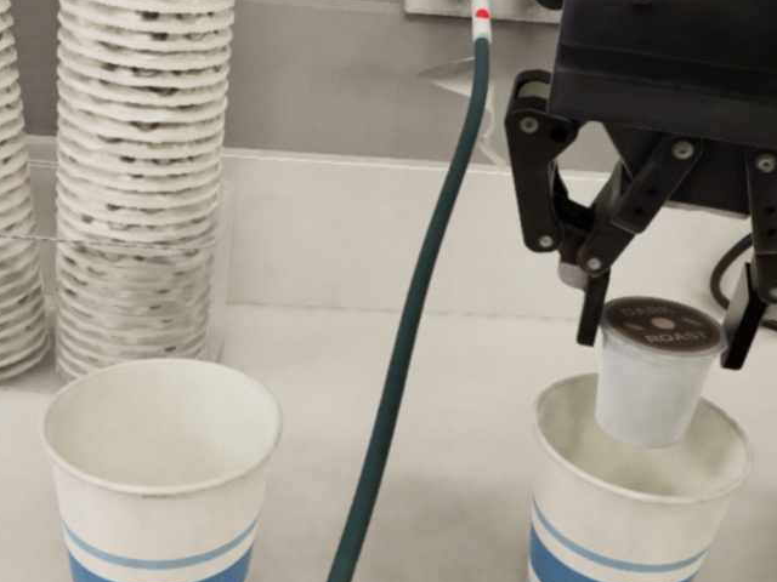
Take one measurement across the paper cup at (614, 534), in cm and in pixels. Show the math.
Real size ≈ 7.3 cm
Opposite edges: (530, 532), (713, 537)
Size in the image = √((713 - 530)² + (537 - 532)²) = 183 px
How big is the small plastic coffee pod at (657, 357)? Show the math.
Real size ≈ 6.0 cm
Opposite edges: (640, 447), (669, 300)
Size in the image = √((669 - 640)² + (447 - 300)²) = 150 px
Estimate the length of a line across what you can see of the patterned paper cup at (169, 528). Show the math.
Real size ≈ 7.2 cm
Opposite edges: (66, 551), (260, 509)
Size in the image = √((260 - 66)² + (551 - 509)²) = 198 px
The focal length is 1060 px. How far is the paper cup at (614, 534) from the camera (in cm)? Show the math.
Distance from the camera = focal length × real size / size in the image = 1060 × 7.3 / 183 = 42.3 cm
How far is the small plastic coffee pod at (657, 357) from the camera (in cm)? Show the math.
Distance from the camera = focal length × real size / size in the image = 1060 × 6.0 / 150 = 42.4 cm
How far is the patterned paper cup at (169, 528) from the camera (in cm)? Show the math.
Distance from the camera = focal length × real size / size in the image = 1060 × 7.2 / 198 = 38.5 cm
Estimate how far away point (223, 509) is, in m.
0.374
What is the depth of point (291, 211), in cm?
70.8
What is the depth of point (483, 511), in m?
0.552
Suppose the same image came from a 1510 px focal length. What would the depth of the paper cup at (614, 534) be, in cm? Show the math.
Distance from the camera = focal length × real size / size in the image = 1510 × 7.3 / 183 = 60.2 cm
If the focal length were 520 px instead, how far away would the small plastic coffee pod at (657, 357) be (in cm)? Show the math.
Distance from the camera = focal length × real size / size in the image = 520 × 6.0 / 150 = 20.8 cm
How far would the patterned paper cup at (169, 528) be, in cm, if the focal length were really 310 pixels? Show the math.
Distance from the camera = focal length × real size / size in the image = 310 × 7.2 / 198 = 11.3 cm
